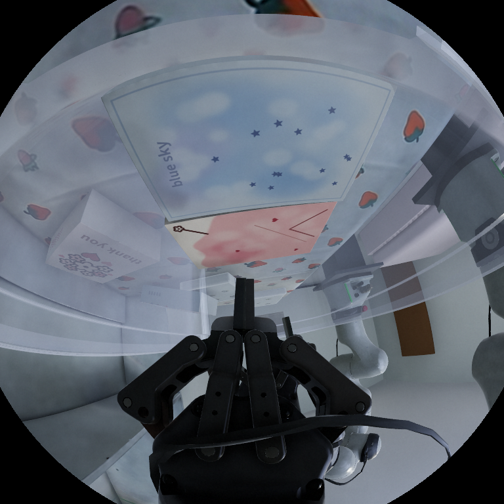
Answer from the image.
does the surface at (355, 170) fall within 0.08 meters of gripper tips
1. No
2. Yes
1.

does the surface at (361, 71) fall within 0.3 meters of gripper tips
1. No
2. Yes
2.

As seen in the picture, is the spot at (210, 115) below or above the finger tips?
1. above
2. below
1.

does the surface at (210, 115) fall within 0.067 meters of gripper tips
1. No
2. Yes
1.

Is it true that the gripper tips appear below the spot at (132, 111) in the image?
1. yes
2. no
1.

